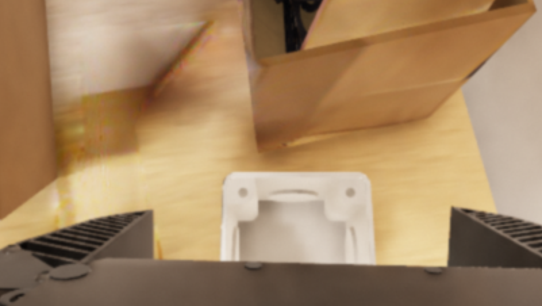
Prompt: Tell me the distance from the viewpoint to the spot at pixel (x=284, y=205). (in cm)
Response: Roughly 22.3 centimeters

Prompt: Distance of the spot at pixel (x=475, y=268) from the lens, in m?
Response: Roughly 0.064 meters

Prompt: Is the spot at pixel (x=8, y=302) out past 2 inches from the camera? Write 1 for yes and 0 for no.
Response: 1

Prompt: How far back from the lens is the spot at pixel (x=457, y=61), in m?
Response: Roughly 0.167 meters

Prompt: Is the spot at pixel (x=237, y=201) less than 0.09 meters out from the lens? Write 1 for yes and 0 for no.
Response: 0

